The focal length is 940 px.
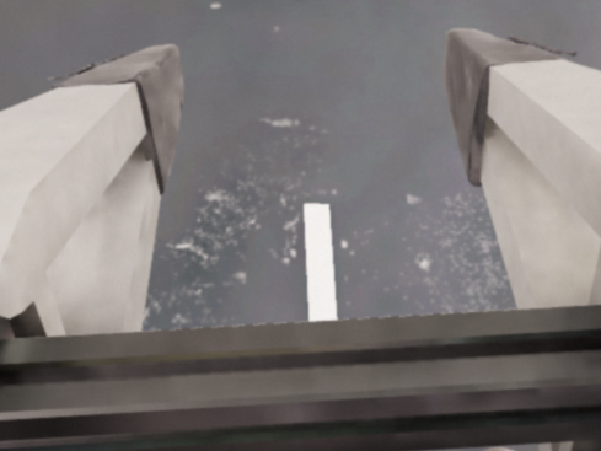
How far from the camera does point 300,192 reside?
328mm

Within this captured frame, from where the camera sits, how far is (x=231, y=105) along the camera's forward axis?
14.14 inches

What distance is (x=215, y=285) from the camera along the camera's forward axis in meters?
0.30

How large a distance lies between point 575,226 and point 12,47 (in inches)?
12.17

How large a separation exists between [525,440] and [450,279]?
0.21 m

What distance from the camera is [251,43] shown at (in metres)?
0.38

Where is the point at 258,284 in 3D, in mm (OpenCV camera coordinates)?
(-13, 19, 304)

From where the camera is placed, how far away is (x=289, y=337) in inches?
3.66

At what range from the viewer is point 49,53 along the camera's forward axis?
387 mm

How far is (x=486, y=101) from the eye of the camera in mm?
142

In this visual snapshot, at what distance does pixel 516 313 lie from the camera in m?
0.09

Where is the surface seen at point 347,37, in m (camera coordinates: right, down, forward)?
(0.019, -0.077, 0.381)

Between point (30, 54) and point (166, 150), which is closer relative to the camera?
point (166, 150)

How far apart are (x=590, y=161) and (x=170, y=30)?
0.32m

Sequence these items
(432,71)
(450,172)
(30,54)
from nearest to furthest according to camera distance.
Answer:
(450,172) → (432,71) → (30,54)

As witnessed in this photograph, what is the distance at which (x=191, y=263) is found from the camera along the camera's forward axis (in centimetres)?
31.1

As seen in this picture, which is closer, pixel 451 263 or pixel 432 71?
pixel 451 263

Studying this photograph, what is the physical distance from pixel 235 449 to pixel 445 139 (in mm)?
259

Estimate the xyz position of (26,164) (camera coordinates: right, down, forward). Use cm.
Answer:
(-3.0, -0.7, 10.4)

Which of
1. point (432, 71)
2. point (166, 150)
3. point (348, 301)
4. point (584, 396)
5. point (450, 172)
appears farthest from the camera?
point (432, 71)

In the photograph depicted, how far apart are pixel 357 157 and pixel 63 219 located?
23.6 cm
